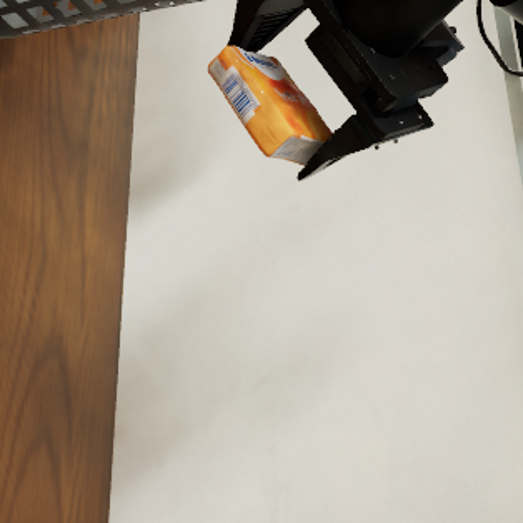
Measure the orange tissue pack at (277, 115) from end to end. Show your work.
True size ~ 8.0 cm
Opposite edges: (225, 46), (309, 158)
Size in pixels = sqrt((309 - 225)**2 + (158 - 46)**2) = 140 px
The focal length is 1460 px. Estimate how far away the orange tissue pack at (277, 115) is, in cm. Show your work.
Depth = focal length * true size / size in pixels = 1460 * 8.0 / 140 = 83.4 cm
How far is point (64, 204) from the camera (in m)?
1.255
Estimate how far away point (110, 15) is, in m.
1.160
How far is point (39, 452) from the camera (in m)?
1.098
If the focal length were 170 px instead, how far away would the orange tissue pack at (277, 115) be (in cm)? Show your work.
Depth = focal length * true size / size in pixels = 170 * 8.0 / 140 = 9.7 cm
